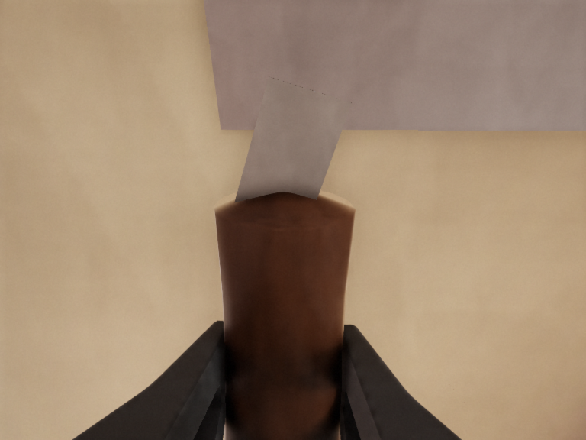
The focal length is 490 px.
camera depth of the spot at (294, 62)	7.7 centimetres
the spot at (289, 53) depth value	7.6 centimetres
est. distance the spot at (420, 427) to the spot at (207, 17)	6.8 centimetres
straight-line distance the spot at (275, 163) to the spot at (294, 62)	1.7 centimetres
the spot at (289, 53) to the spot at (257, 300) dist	4.3 centimetres
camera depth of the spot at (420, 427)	7.0 centimetres
